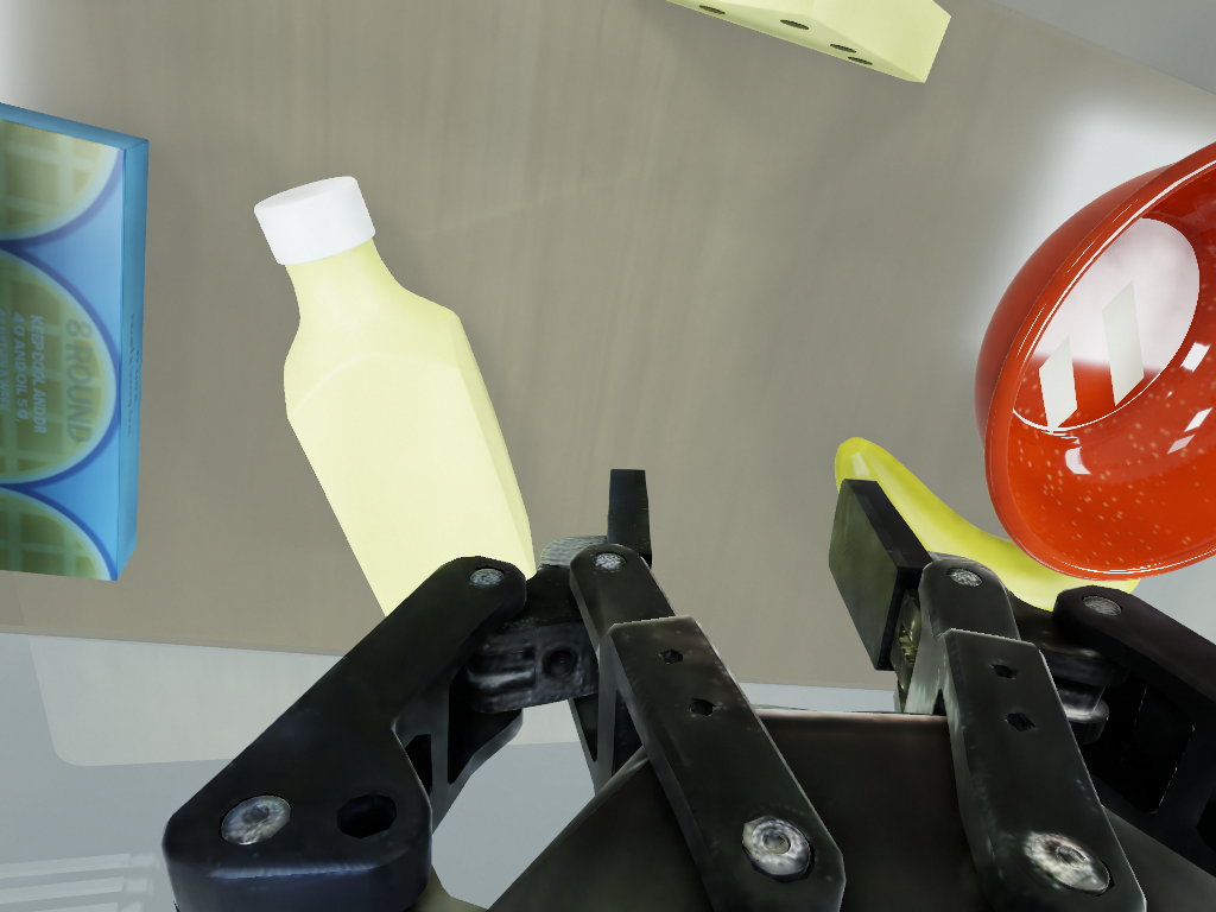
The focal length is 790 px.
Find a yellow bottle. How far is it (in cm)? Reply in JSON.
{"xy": [400, 474], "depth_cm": 22.3}
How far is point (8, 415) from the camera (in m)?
0.22
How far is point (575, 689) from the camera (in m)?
0.12
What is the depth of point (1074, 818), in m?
0.07
